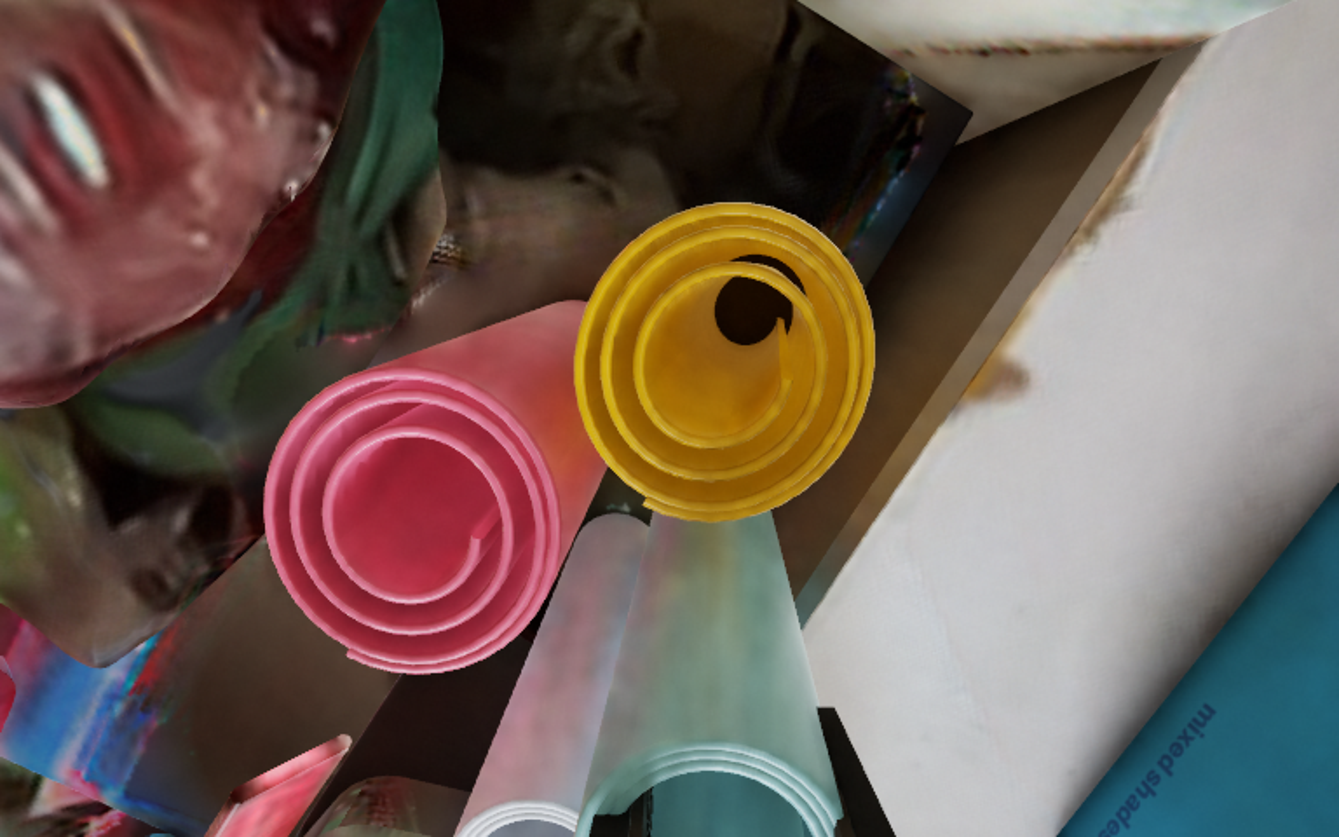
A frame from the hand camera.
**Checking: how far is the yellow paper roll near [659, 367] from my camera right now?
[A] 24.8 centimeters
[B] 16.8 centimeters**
[B]

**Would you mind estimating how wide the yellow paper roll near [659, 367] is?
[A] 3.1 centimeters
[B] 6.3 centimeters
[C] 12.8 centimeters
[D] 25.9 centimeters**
[B]

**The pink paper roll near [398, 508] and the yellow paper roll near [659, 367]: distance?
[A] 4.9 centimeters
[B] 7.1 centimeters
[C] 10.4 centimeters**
[B]

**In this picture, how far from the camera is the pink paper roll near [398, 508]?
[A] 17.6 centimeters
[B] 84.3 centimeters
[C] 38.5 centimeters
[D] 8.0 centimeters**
[A]

